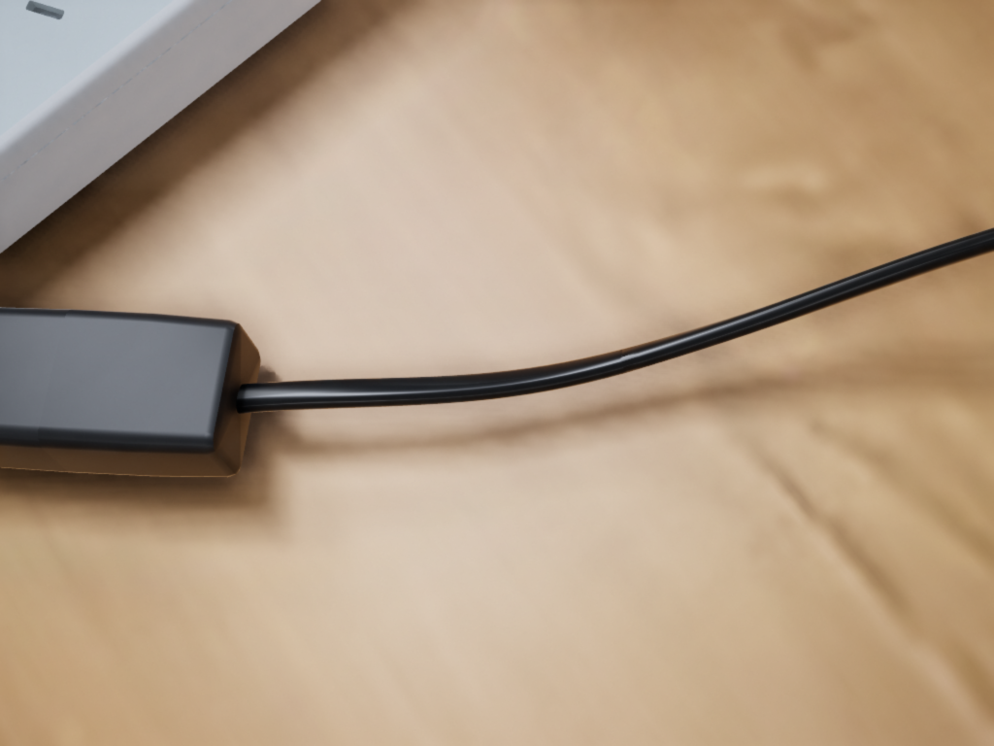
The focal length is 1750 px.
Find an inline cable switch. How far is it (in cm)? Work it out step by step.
Location: (112, 389)
Edges: (123, 474), (131, 311)
Size in pixels = sqrt((131 - 123)^2 + (474 - 311)^2) = 163 px
Physical size ≈ 2.8 cm
Depth = focal length * physical size / size in pixels = 1750 * 2.8 / 163 = 30.1 cm
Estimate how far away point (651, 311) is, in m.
0.308
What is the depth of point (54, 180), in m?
0.318
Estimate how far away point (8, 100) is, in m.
0.303
